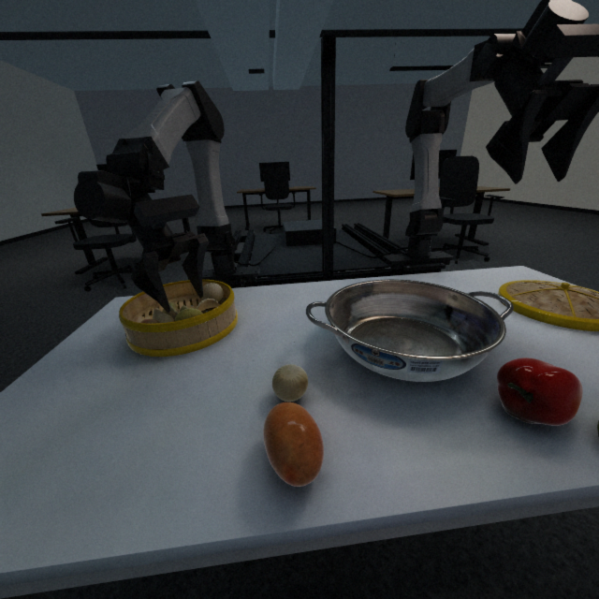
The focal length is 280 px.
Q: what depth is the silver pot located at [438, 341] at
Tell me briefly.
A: Its depth is about 0.504 m.
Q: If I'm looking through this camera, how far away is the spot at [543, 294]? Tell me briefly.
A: 0.588 m.
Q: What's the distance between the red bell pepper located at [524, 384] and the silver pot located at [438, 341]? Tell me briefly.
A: approx 0.179 m
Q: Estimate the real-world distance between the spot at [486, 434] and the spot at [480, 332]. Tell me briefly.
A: The distance is about 0.193 m.
